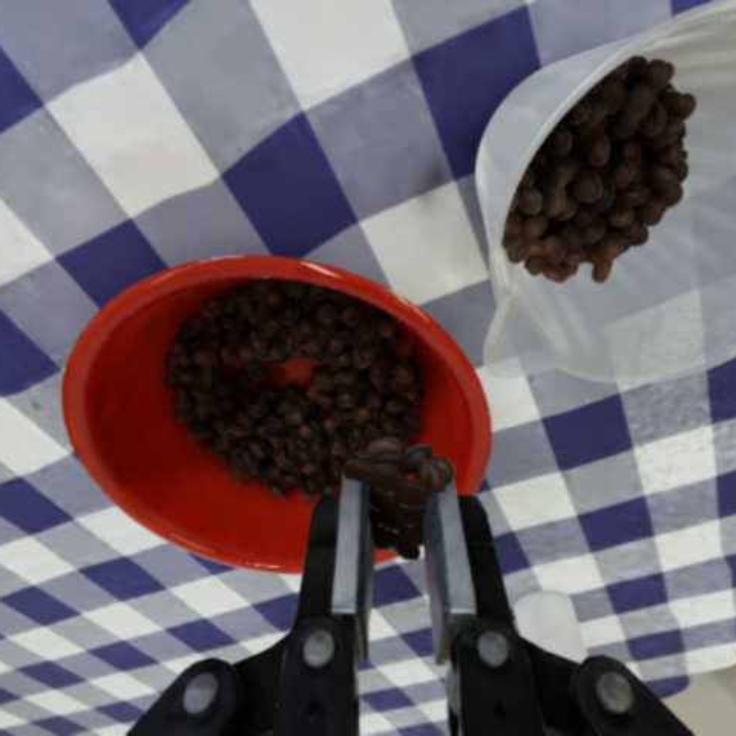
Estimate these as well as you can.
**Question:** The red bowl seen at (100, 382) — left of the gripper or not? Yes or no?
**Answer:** yes

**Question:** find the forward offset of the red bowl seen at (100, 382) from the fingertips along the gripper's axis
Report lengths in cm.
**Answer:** 5.7cm

